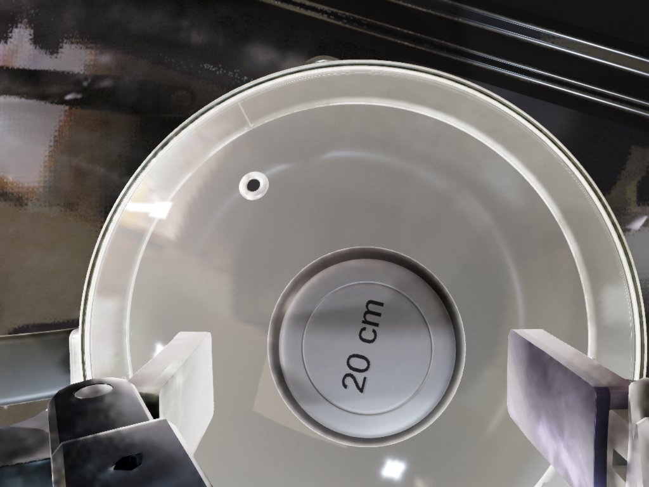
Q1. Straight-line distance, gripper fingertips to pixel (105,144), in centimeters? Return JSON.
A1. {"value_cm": 24}

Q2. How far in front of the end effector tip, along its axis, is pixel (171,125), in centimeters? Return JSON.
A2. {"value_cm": 17}

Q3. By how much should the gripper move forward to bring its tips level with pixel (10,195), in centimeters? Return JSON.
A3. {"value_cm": 17}

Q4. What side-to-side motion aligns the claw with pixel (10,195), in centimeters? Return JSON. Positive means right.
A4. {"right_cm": -20}

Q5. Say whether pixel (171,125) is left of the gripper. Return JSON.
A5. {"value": true}

